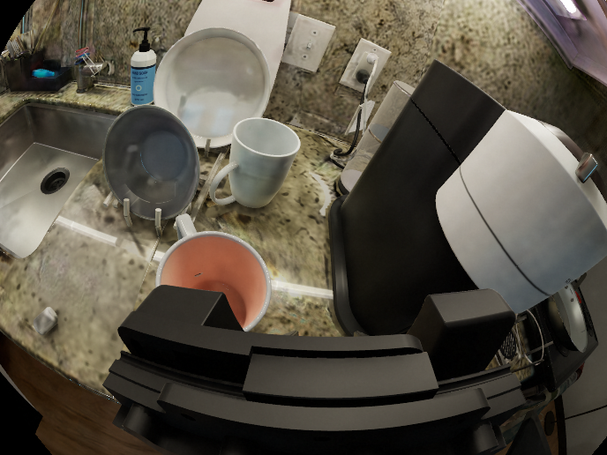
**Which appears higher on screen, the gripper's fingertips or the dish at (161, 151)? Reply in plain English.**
The dish at (161, 151) is higher in the picture.

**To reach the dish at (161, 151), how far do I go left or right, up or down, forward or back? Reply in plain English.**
The gripper-frame move from the fingertips to the dish at (161, 151) is 21.9 cm left, 10.4 cm up and 17.3 cm forward.

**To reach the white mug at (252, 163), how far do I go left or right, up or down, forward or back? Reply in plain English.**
The gripper-frame move from the fingertips to the white mug at (252, 163) is 9.3 cm left, 7.6 cm up and 18.7 cm forward.

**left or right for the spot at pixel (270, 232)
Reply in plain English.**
For alignment with the spot at pixel (270, 232), the direction of travel is left.

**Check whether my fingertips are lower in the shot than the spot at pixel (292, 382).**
No.

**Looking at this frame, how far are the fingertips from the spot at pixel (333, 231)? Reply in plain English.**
The separation between the fingertips and the spot at pixel (333, 231) measures 24.6 cm.

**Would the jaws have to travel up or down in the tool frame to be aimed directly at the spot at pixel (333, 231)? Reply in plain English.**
To aim directly at the spot at pixel (333, 231), the end effector must shift, in its own frame, down.

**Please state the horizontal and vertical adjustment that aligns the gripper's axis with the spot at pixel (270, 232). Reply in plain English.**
In the gripper's own frame, pointing the fingers straight at the spot at pixel (270, 232) calls for a shift of 8.4 cm left and 3.0 cm down.

